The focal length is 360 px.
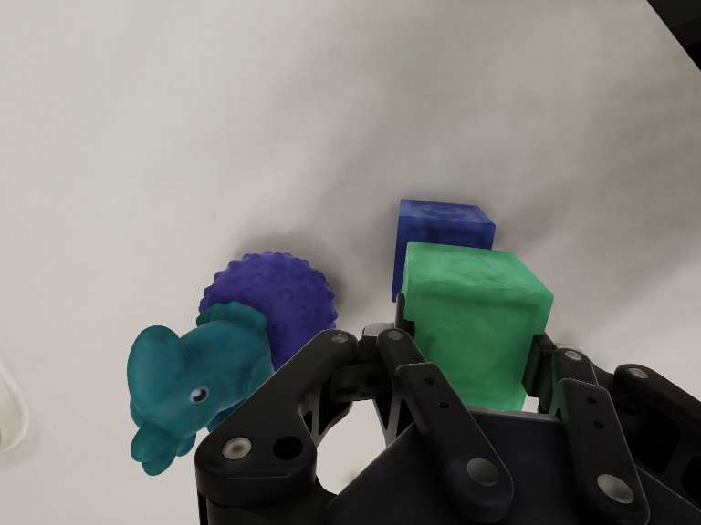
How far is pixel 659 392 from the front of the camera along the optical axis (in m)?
0.096

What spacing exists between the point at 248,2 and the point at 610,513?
0.277 meters

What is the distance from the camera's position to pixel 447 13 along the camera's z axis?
20.4 centimetres

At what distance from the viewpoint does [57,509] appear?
419 millimetres

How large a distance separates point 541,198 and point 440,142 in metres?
0.078

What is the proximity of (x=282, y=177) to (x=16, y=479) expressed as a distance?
439mm

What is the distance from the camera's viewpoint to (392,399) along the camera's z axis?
102 mm

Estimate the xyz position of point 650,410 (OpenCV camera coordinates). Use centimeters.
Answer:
(9.8, 4.8, 10.7)

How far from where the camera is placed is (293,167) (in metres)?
0.250

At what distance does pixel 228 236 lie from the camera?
10.85 inches

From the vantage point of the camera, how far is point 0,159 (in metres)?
0.282

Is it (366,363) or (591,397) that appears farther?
(366,363)

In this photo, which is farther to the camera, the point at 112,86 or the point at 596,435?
the point at 112,86

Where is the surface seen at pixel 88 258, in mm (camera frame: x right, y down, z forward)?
(-199, -3, 301)

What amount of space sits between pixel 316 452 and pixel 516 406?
101 millimetres

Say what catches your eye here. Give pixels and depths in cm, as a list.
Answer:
- teal toy (165, 409): 14.5 cm

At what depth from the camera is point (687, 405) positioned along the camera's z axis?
0.091 meters

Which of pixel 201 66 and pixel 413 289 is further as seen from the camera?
pixel 201 66
